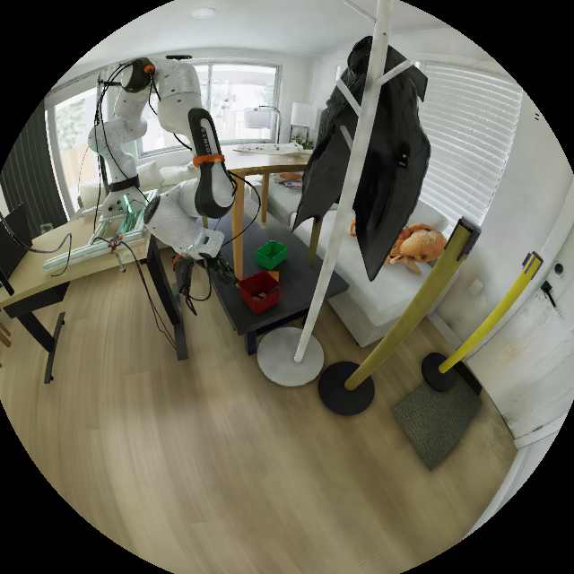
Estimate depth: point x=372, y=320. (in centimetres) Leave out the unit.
99.5

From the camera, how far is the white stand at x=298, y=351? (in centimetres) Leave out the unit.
105.1

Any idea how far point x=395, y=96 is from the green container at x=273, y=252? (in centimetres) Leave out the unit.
92.8

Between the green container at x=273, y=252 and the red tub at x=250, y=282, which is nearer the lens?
red tub

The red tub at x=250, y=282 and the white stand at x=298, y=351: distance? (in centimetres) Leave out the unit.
44.3

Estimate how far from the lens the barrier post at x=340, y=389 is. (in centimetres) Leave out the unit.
99.1

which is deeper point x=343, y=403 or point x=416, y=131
point x=343, y=403

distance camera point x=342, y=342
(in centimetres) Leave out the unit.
126.6

